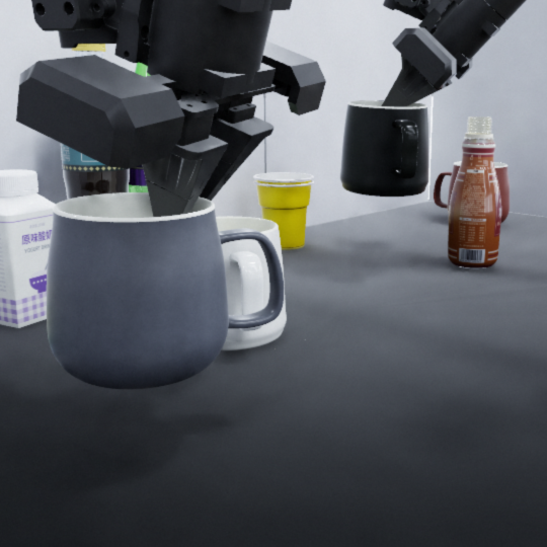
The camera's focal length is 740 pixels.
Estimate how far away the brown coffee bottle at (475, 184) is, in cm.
80.3
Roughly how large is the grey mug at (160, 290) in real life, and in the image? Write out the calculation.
Real span ≈ 12.5 cm
Edges: (46, 290), (283, 290)
Span in the image = 283 - 46 = 237 px
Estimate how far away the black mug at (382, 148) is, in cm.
75.7
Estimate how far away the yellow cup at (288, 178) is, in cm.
89.6
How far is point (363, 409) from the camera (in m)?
0.470
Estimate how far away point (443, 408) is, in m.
0.473
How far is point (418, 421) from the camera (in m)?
0.454
